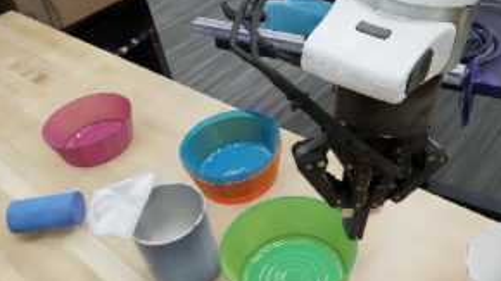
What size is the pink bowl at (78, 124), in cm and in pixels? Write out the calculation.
Physical size ≈ 12.4 cm
Edges: (41, 130), (133, 130)
Size in the image = 133 − 41 = 92 px
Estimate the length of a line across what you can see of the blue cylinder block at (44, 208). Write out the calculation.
Physical size ≈ 3.7 cm
Edges: (43, 196), (48, 229)
Size in the image = √((48 − 43)² + (229 − 196)²) = 33 px
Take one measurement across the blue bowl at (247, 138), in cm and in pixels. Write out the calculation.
Physical size ≈ 11.9 cm
Edges: (179, 147), (279, 147)
Size in the image = 279 − 179 = 100 px
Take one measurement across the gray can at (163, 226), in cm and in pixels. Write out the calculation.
Physical size ≈ 13.9 cm
Edges: (116, 183), (219, 278)
Size in the image = √((219 − 116)² + (278 − 183)²) = 140 px
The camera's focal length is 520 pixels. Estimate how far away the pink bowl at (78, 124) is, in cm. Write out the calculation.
Depth = focal length × physical size / size in the image = 520 × 12.4 / 92 = 70.1 cm
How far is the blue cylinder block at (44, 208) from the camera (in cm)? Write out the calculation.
Depth = focal length × physical size / size in the image = 520 × 3.7 / 33 = 58.3 cm
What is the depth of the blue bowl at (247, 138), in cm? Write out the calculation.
Depth = focal length × physical size / size in the image = 520 × 11.9 / 100 = 61.9 cm
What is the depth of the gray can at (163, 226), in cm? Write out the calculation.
Depth = focal length × physical size / size in the image = 520 × 13.9 / 140 = 51.6 cm
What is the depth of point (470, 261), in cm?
42.1
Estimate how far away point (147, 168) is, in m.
0.677
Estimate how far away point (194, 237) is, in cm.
47.6
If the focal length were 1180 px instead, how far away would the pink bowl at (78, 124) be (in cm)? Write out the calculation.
Depth = focal length × physical size / size in the image = 1180 × 12.4 / 92 = 159.0 cm
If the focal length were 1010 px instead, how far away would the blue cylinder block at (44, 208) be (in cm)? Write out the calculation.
Depth = focal length × physical size / size in the image = 1010 × 3.7 / 33 = 113.2 cm
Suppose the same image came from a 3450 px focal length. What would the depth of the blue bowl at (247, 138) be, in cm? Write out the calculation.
Depth = focal length × physical size / size in the image = 3450 × 11.9 / 100 = 410.6 cm
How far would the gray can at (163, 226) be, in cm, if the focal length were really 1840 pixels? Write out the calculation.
Depth = focal length × physical size / size in the image = 1840 × 13.9 / 140 = 182.7 cm
